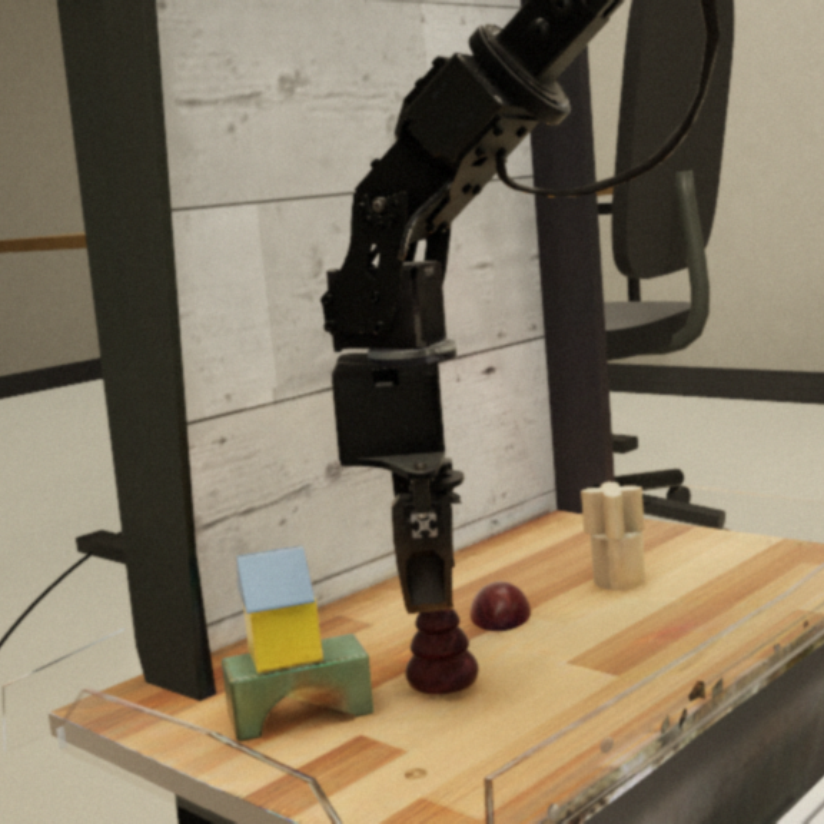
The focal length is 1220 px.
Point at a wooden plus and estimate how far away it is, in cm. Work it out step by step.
Position in the image: (618, 505)
Edge pixels: (582, 512), (643, 508)
Size in pixels = sqrt((643 - 582)^2 + (512 - 508)^2) = 61 px
Actual size ≈ 3.4 cm
Distance = focal length * actual size / size in pixels = 1220 * 3.4 / 61 = 68.0 cm
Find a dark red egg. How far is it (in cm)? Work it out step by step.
Position in the image: (501, 604)
Edge pixels: (471, 605), (530, 605)
Size in pixels = 530 - 471 = 59 px
Actual size ≈ 3.2 cm
Distance = focal length * actual size / size in pixels = 1220 * 3.2 / 59 = 66.2 cm
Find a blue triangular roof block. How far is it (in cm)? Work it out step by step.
Position in the image: (258, 594)
Edge pixels: (237, 585), (308, 573)
Size in pixels = sqrt((308 - 237)^2 + (585 - 573)^2) = 72 px
Actual size ≈ 3.1 cm
Distance = focal length * actual size / size in pixels = 1220 * 3.1 / 72 = 52.5 cm
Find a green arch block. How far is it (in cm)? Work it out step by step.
Position in the image: (334, 687)
Edge pixels: (226, 701), (370, 673)
Size in pixels = sqrt((370 - 226)^2 + (701 - 673)^2) = 147 px
Actual size ≈ 6.3 cm
Distance = focal length * actual size / size in pixels = 1220 * 6.3 / 147 = 52.3 cm
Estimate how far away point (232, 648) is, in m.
0.637
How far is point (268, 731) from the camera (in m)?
0.534
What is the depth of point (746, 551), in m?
0.720
